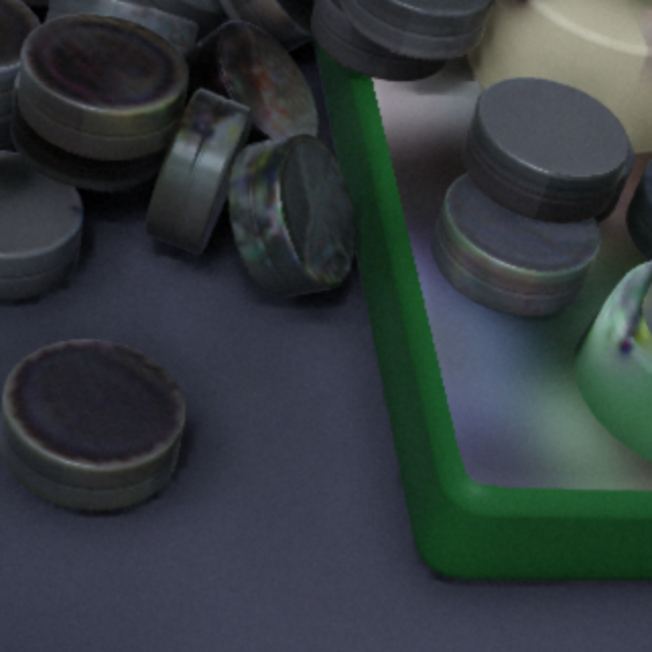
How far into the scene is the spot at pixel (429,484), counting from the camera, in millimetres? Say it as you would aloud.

three hundred five millimetres

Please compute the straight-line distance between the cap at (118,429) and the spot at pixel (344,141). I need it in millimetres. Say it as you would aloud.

one hundred thirteen millimetres

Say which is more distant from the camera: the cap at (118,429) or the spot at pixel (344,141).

the spot at pixel (344,141)

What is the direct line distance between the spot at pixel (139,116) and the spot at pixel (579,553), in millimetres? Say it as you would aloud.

one hundred twenty-four millimetres

